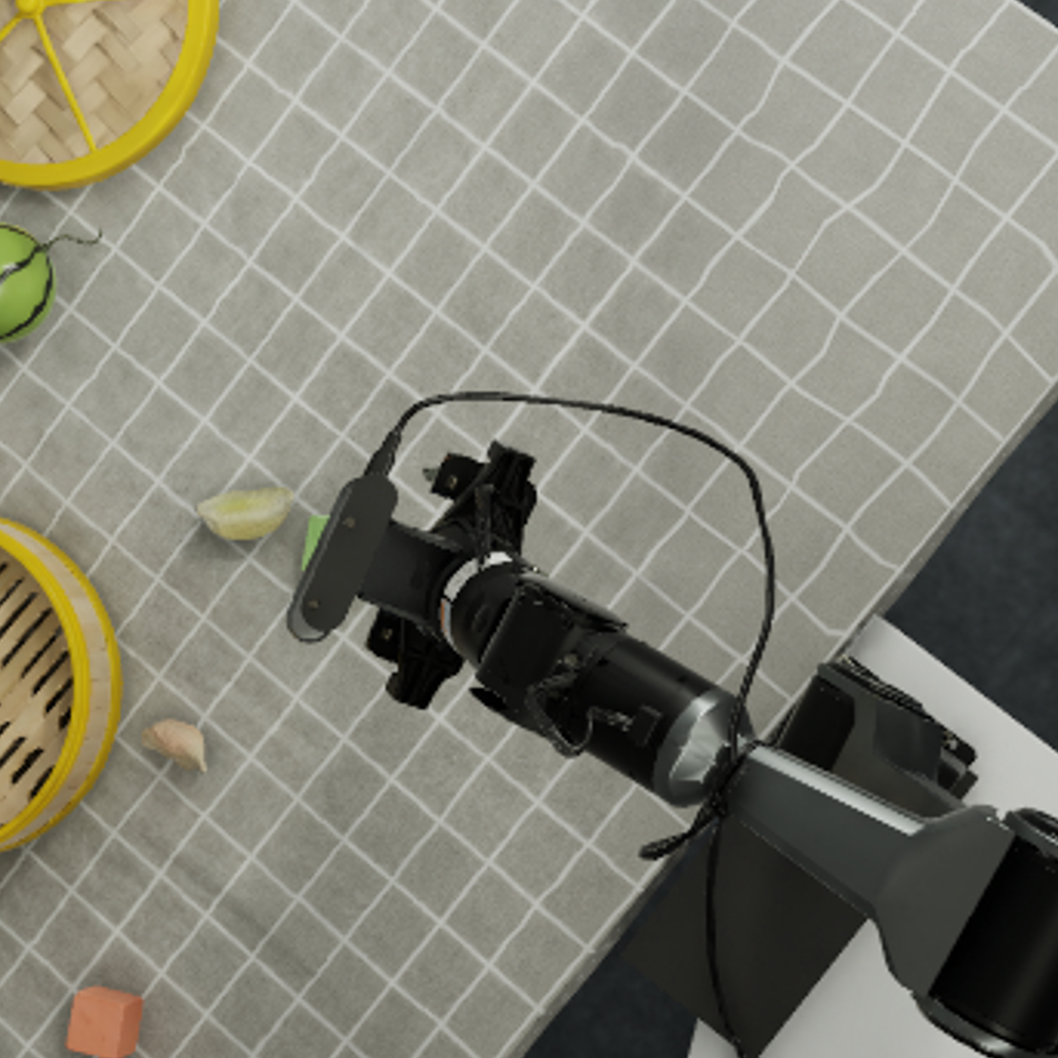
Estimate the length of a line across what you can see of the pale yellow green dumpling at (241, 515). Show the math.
Actual size ~ 5.2 cm
Edge pixels: (204, 519), (289, 510)
Size in the image = sqrt((289 - 204)**2 + (519 - 510)**2) = 85 px
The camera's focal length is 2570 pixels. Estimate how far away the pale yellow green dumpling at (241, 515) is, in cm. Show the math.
Depth = focal length * actual size / size in the image = 2570 * 5.2 / 85 = 157.2 cm
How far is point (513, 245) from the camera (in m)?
1.531
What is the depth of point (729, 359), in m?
1.489
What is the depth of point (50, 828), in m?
1.622
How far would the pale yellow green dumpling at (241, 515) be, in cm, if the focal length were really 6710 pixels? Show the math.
Depth = focal length * actual size / size in the image = 6710 * 5.2 / 85 = 410.5 cm
